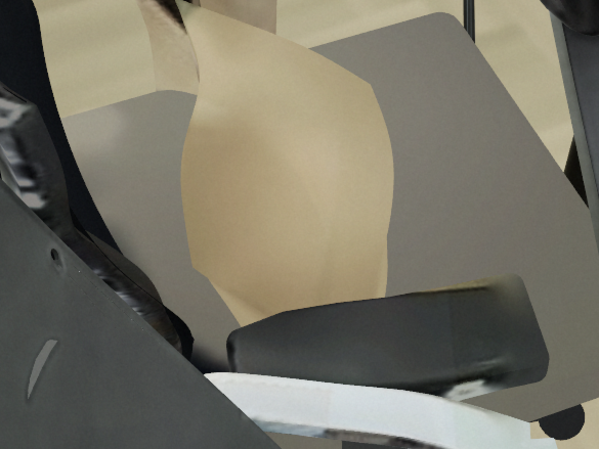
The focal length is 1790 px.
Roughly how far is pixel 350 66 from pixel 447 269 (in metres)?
0.27

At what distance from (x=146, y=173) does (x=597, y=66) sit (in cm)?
49.8

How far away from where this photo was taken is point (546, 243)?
1.67 metres

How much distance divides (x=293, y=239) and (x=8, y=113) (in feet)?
1.69

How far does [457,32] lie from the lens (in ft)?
6.08

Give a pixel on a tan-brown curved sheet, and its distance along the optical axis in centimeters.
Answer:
[294, 164], 154.7 centimeters

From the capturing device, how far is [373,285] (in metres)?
1.50

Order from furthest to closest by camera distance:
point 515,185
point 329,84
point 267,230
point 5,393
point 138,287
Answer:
point 515,185 > point 329,84 > point 267,230 > point 138,287 > point 5,393

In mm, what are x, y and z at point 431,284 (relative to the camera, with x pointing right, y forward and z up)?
(121, 1638, -55)

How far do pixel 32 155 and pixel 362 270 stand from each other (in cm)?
50.3

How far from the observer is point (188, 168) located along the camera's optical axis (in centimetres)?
157.2

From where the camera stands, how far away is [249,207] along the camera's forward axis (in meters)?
1.53

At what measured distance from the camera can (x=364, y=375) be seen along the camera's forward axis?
4.370 ft

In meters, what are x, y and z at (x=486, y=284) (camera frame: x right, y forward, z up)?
(0.145, 1.386, -0.047)

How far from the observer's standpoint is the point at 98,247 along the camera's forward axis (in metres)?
1.19

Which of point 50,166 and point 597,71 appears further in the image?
point 597,71

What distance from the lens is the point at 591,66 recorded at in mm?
1401

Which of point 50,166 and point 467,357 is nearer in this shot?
point 50,166
